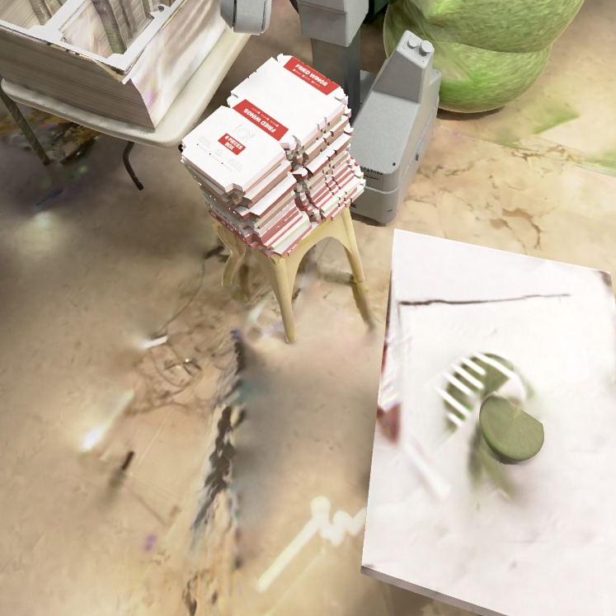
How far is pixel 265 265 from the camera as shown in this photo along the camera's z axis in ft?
5.538

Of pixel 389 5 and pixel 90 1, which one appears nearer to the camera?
pixel 90 1

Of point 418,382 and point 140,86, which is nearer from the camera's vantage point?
point 418,382

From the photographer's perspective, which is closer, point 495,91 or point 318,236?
point 318,236

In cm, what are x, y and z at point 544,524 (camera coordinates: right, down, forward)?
(41.6, 38.0, 97.6)

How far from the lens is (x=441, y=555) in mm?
981

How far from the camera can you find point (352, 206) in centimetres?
209.7

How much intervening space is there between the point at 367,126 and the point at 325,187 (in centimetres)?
44.4

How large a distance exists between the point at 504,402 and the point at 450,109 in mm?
1542

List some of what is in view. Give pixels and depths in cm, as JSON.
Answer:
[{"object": "yellowish-tan stool", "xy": [278, 269], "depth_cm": 165.3}]

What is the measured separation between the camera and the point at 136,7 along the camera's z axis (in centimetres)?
159.7

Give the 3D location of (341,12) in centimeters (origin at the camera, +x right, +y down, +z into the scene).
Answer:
(9.3, -81.5, 153.5)

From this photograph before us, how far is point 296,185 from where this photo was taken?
4.545 ft

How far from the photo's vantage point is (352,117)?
6.564 feet

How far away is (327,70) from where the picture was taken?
179.1cm

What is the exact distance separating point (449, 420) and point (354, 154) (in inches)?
42.76

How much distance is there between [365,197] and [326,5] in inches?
25.84

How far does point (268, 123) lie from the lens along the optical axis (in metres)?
1.289
